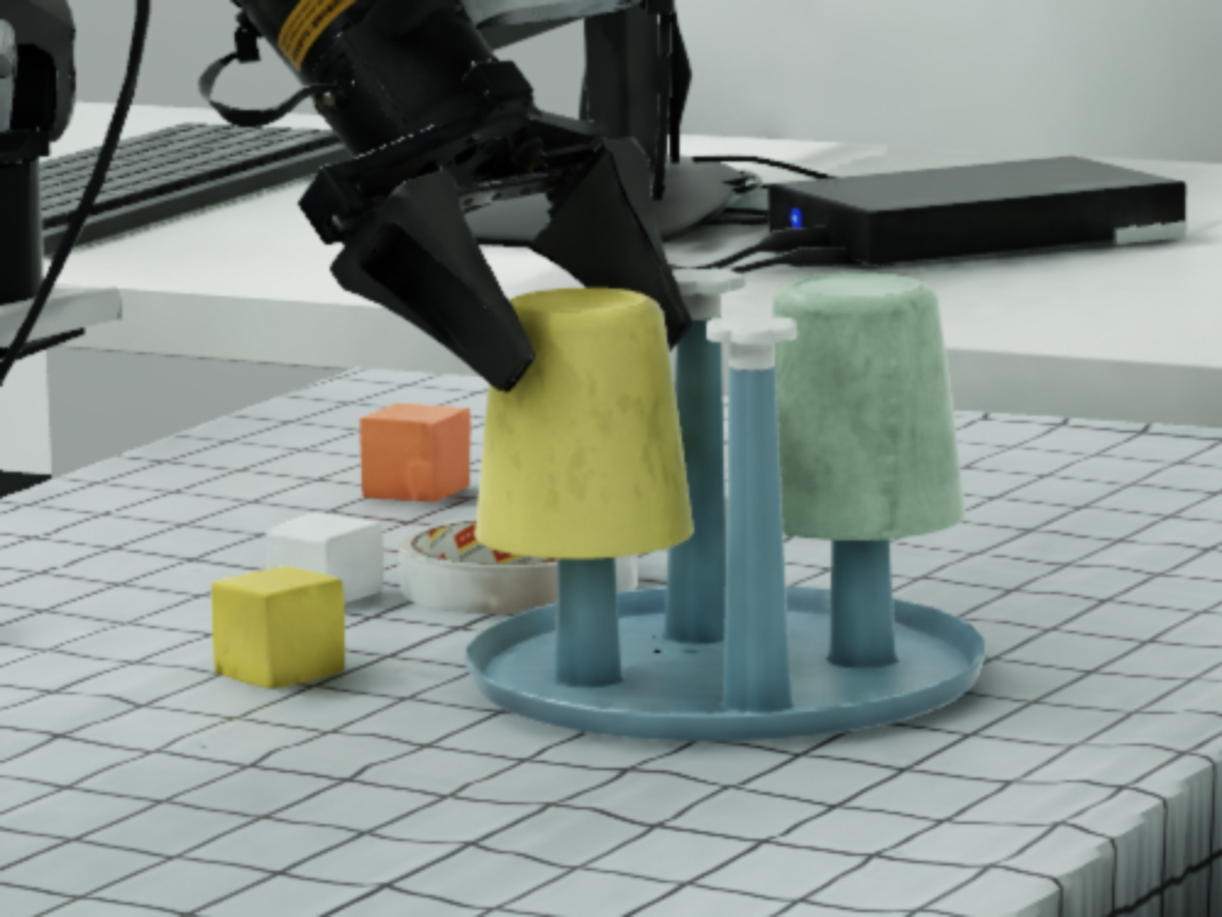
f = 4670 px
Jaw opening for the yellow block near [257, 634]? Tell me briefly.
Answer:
Width-wise, the yellow block near [257, 634] comes in at 0.05 m.
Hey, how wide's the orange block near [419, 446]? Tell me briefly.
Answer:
The orange block near [419, 446] measures 0.05 m across.
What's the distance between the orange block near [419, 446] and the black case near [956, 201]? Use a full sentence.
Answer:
The direct distance between the orange block near [419, 446] and the black case near [956, 201] works out to 0.54 m.
